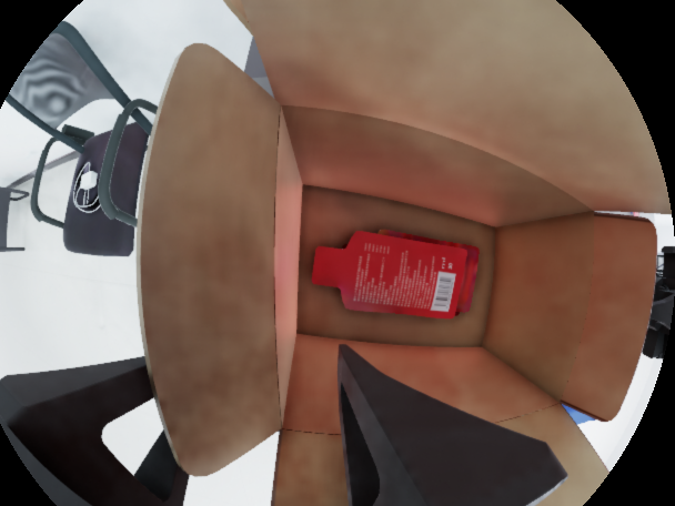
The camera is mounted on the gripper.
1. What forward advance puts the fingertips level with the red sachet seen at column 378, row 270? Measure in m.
0.116 meters
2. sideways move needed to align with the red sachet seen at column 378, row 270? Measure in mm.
66 millimeters right
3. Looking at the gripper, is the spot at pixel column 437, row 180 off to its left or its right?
Right
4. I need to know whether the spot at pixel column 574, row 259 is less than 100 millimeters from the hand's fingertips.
No
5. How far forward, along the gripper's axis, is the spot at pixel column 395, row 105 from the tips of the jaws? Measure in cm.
1.7 centimeters
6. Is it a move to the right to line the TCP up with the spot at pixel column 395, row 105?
Yes
